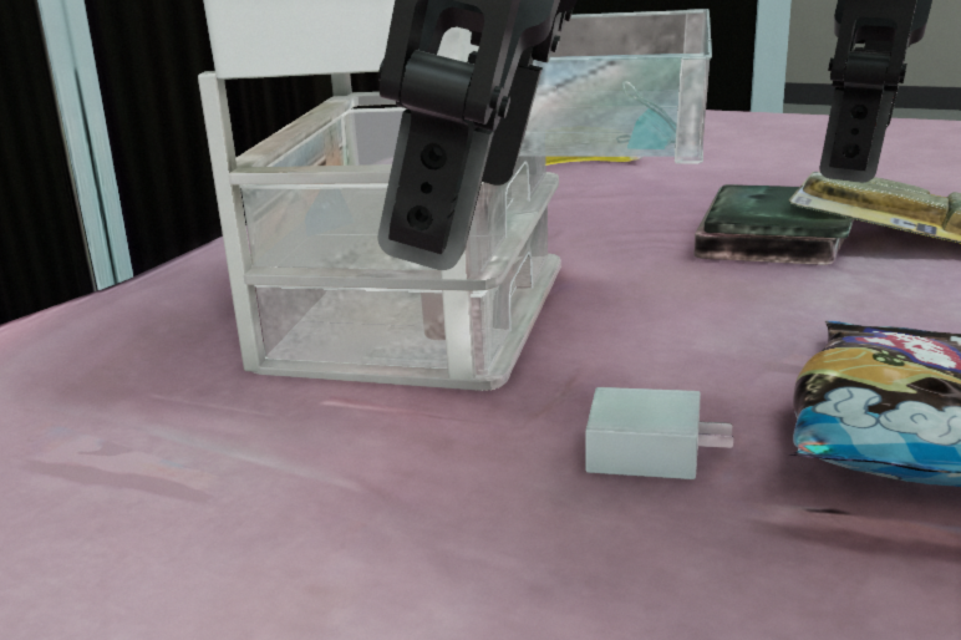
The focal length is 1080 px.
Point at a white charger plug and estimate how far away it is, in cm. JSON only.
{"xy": [629, 430], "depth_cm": 51.4}
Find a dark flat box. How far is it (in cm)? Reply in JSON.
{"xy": [746, 224], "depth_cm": 75.7}
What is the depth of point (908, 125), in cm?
104.5
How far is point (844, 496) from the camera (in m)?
0.490
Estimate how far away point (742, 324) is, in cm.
66.8
